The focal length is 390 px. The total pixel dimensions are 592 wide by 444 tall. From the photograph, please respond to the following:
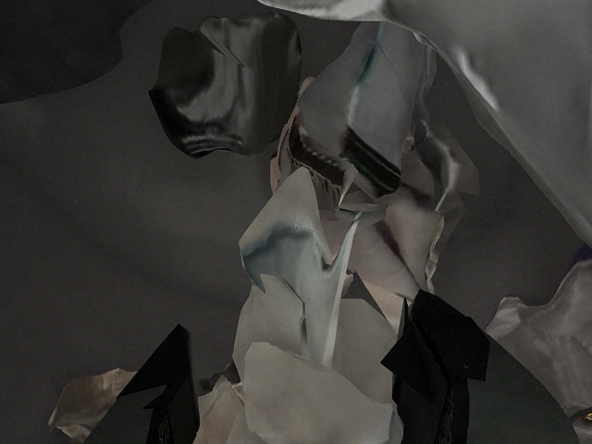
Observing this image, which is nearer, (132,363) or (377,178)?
(377,178)

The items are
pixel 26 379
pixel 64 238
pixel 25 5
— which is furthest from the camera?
pixel 64 238

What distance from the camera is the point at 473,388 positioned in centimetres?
6.4

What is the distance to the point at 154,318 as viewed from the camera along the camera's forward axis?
0.205m

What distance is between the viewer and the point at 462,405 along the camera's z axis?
0.207ft

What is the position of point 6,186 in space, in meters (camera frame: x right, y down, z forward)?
(-0.125, -0.015, 0.166)

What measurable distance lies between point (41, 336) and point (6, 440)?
0.039 meters

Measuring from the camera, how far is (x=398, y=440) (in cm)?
8.4

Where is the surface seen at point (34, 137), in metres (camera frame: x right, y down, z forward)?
(-0.112, -0.036, 0.165)

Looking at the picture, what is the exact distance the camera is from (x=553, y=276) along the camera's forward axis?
0.180 meters

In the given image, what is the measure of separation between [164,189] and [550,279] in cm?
18.8

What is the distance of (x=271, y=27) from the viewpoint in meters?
0.134

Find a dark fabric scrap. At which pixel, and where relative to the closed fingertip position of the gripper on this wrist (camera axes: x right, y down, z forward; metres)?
[256,78], offset (-0.011, -0.085, 0.018)

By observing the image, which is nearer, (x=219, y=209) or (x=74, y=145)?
(x=74, y=145)

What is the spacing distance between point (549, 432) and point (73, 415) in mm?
151

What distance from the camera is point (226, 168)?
18.6cm

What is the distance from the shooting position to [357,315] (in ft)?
0.379

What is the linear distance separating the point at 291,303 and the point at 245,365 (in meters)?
0.016
